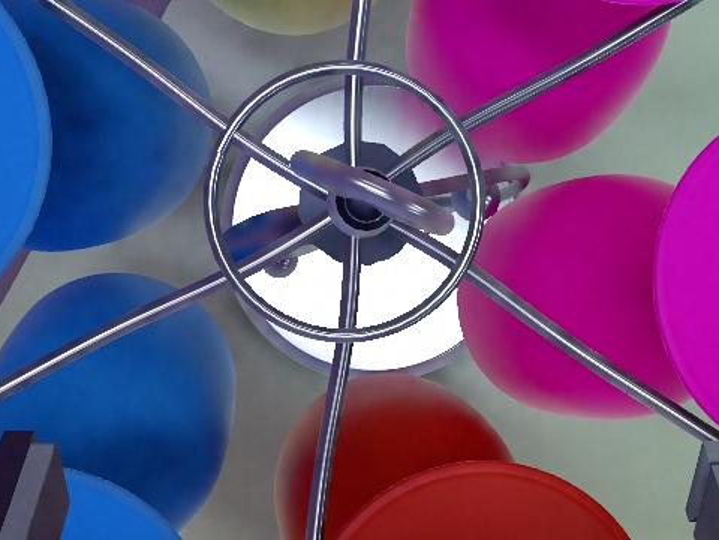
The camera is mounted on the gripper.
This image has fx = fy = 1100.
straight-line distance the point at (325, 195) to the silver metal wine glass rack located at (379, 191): 5.1 cm
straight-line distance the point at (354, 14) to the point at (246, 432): 34.7 cm
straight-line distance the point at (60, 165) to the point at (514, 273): 13.4 cm
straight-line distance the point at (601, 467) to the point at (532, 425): 4.0 cm
